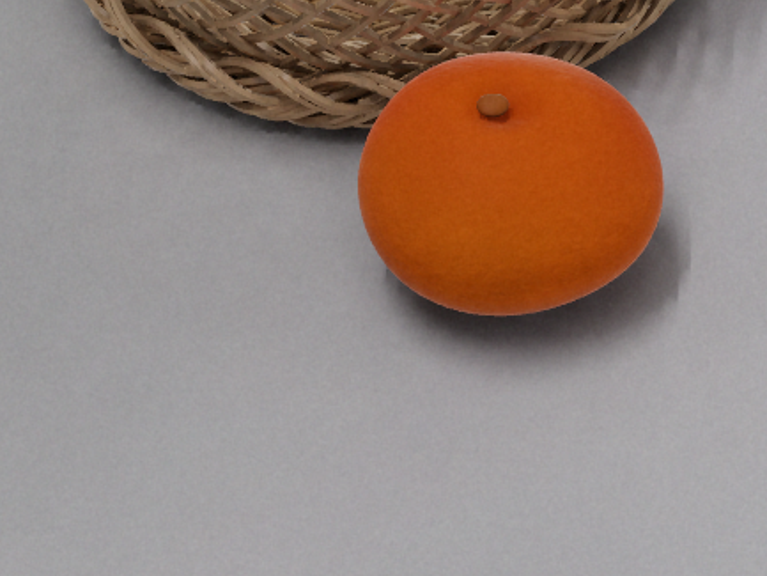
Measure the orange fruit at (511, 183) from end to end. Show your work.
Physical span ~ 7.6 cm
Edges: (358, 183), (663, 183)
Span in the image = 663 - 358 = 305 px
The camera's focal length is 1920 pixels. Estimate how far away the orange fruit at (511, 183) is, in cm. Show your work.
Depth = focal length * physical span / span in the image = 1920 * 7.6 / 305 = 47.8 cm
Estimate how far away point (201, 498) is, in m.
0.459
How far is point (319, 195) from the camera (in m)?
0.525
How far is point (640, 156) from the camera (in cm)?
47.3
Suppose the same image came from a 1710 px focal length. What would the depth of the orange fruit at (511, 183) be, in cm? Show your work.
Depth = focal length * physical span / span in the image = 1710 * 7.6 / 305 = 42.6 cm
